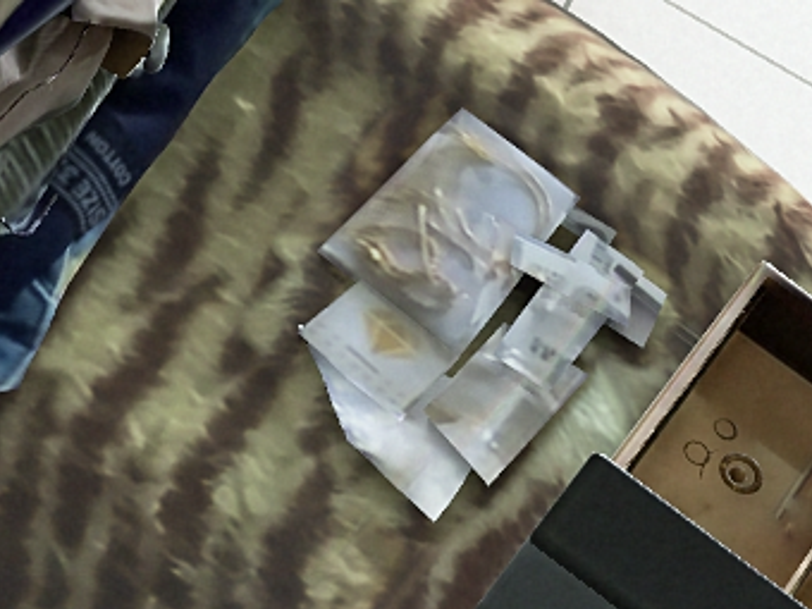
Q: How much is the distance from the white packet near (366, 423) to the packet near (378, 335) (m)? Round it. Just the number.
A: 0.03
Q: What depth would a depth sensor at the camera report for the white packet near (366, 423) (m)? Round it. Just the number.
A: 0.98
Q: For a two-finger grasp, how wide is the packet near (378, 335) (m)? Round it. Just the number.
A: 0.04
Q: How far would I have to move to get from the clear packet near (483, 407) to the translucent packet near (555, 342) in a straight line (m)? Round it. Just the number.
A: 0.04
